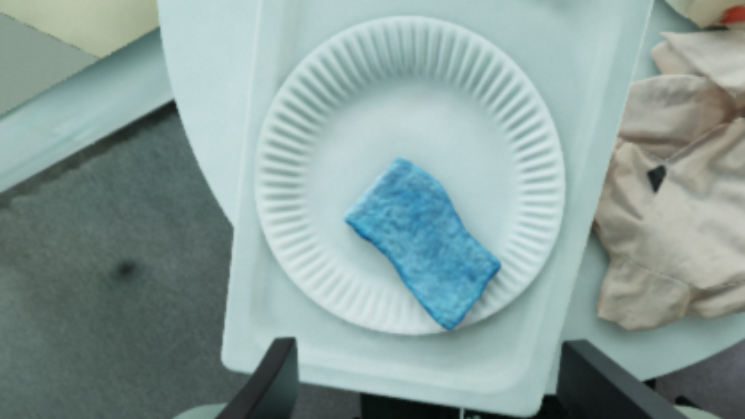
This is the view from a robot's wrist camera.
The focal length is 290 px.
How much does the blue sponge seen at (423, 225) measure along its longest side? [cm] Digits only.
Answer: 11.1
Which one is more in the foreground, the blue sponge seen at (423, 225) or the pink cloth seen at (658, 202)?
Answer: blue sponge
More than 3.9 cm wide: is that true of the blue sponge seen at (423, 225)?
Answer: Yes.
